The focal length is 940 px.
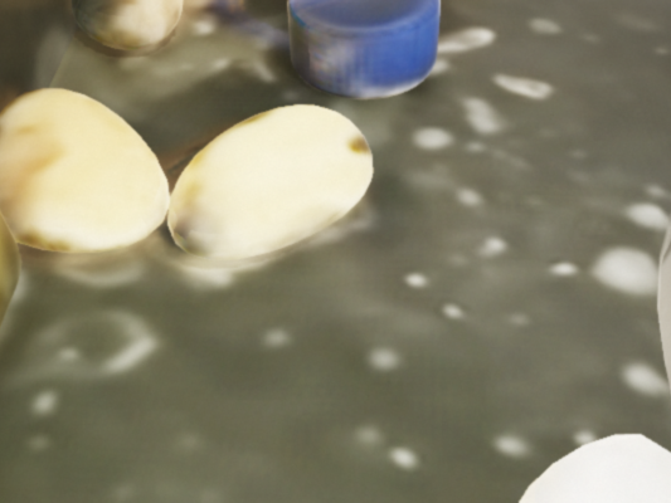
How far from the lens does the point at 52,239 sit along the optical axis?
165 mm

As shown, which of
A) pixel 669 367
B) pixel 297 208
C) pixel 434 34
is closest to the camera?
pixel 297 208

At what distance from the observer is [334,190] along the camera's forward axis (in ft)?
0.551

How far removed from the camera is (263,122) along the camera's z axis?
0.177 metres

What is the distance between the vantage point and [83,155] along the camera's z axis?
172 mm

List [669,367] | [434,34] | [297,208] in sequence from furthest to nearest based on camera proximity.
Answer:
[669,367] > [434,34] > [297,208]

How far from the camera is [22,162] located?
0.171m

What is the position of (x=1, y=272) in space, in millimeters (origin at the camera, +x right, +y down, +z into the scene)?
(-57, 4, 161)

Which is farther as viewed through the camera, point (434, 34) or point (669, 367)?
point (669, 367)

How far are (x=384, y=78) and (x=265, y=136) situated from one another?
3.8 centimetres

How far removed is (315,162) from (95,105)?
4.9cm

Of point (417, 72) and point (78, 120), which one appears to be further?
point (417, 72)

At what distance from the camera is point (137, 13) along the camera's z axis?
210 mm

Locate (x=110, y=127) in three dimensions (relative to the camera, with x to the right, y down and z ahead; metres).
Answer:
(-0.043, -0.024, 0.179)

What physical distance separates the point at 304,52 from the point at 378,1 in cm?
1.9

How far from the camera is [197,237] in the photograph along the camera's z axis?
16.2cm

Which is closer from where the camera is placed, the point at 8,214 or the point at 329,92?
the point at 8,214

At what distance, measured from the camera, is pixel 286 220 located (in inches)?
6.45

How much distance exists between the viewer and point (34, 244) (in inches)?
6.57

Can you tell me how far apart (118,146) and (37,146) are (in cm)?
1.5

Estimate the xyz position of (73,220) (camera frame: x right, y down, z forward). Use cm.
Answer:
(-4.6, -0.5, 16.4)

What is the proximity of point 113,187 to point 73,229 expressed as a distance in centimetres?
1.0

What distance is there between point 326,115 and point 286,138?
1.1cm
